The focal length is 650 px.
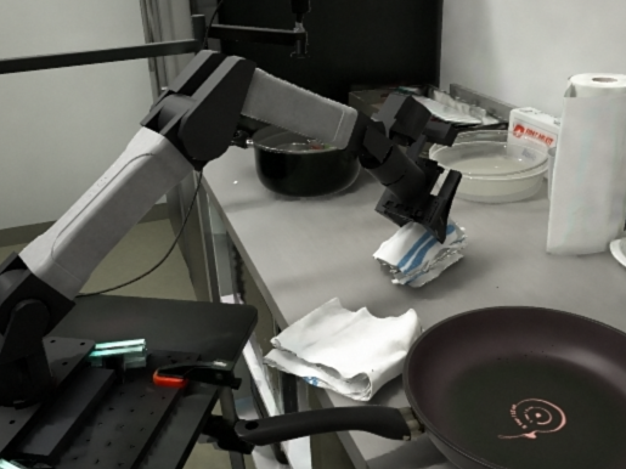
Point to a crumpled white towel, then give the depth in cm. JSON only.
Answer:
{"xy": [411, 253], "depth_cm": 102.9}

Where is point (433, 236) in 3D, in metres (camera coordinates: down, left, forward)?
(0.003, -0.191, 1.020)

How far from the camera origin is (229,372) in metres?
0.740

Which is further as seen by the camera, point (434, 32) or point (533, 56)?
point (434, 32)

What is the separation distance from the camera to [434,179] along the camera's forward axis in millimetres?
983

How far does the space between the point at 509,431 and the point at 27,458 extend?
518mm

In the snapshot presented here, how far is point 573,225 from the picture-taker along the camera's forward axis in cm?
109.8

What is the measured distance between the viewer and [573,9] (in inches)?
54.96

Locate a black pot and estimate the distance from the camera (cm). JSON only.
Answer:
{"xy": [311, 175], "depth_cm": 136.8}

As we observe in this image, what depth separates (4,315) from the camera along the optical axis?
65.5 cm

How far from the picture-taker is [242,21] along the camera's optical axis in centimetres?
172.9

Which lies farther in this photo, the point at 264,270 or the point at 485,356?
the point at 264,270

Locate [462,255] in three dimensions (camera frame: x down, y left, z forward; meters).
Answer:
(0.037, -0.261, 1.123)

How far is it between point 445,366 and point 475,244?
39.0 cm

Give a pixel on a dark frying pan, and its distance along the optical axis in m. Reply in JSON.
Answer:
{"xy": [577, 440], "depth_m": 0.714}

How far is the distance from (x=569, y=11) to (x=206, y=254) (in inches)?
43.83

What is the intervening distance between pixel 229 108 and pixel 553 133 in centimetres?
92.0

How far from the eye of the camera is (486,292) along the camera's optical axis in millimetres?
1021

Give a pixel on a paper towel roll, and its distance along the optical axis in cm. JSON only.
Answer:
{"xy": [601, 190], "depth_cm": 107.4}

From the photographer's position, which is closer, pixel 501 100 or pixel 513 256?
pixel 513 256

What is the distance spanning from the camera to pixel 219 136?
721mm
